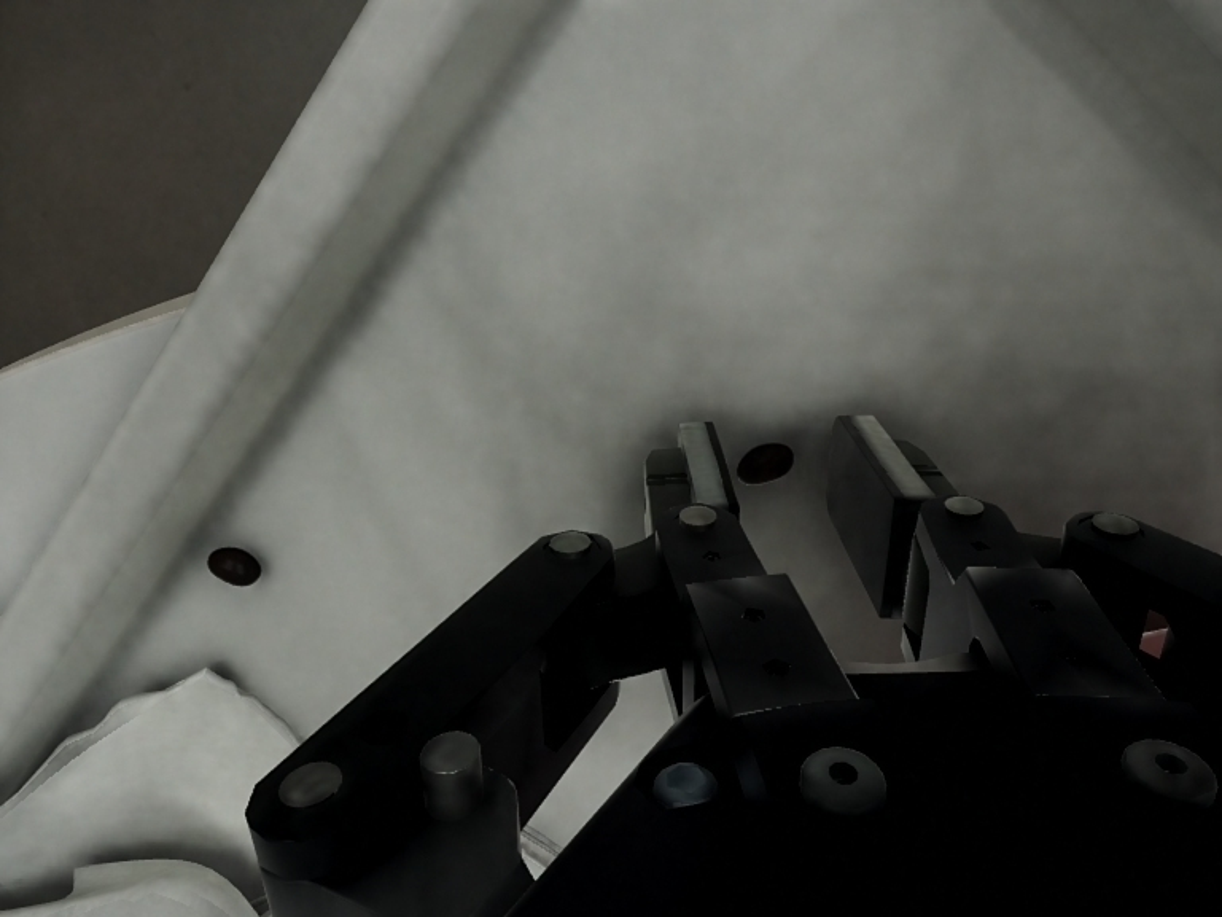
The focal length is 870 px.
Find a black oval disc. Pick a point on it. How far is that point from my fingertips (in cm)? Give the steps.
Where the fingertips would meet: at (770, 468), depth ≈ 17.0 cm
Black oval disc: at (772, 459), depth ≈ 17.3 cm
Forward = object depth - fingertip depth = 17.3 - 17.0 = 0.3 cm
Right of the fingertips ≈ 0.1 cm
Down from the fingertips ≈ -0.2 cm
Total distance = sqrt(forward^2 + right^2 + down^2) = sqrt(0.3^2 + 0.1^2 + (-0.2)^2) = 0.4 cm
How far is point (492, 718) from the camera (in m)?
0.10
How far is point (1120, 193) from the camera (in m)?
0.16
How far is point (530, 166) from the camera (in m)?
0.15
